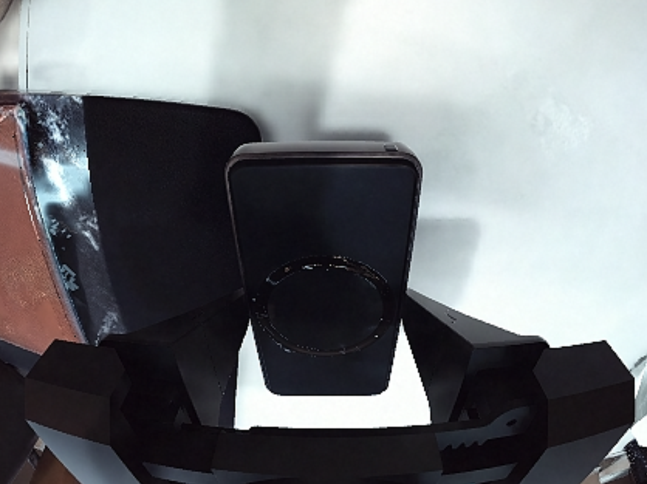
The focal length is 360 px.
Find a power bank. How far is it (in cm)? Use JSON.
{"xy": [330, 280], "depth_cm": 14.5}
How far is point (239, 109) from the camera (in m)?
0.15
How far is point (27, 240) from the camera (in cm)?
17.0
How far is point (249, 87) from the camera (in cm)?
14.2
